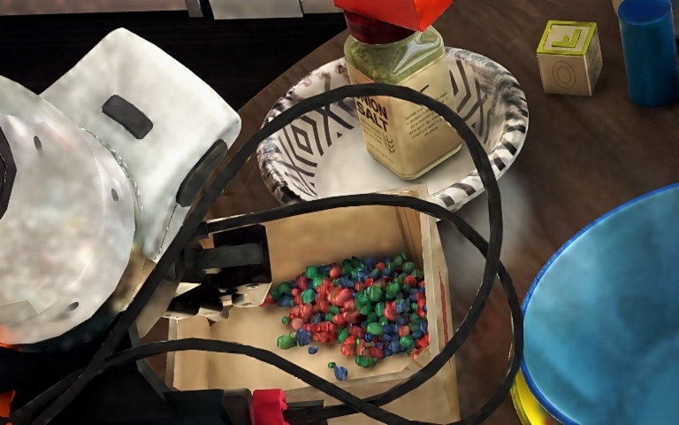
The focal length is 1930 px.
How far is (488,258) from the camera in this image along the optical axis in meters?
0.759

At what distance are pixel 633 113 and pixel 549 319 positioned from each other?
238mm

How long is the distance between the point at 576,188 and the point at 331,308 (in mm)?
155

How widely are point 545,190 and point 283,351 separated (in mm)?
173

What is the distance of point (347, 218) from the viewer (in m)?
0.988

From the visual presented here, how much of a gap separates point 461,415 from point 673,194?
150 millimetres

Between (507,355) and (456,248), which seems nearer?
(507,355)

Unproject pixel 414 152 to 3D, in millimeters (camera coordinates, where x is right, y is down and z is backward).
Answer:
(41, -33, -1057)

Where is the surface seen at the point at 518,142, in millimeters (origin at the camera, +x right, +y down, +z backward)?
(95, -37, -1027)

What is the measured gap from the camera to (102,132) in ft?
2.433

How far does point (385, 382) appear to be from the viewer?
34.91 inches

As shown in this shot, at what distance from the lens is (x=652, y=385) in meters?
0.898

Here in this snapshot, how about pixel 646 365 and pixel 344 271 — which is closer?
pixel 646 365

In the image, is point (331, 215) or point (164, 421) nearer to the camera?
point (164, 421)

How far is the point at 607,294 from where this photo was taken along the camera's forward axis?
90.2cm

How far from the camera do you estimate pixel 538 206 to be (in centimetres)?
104.2

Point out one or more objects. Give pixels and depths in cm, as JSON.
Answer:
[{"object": "letter block", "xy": [567, 45], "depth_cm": 108.7}]

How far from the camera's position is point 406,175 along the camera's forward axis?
106.6cm
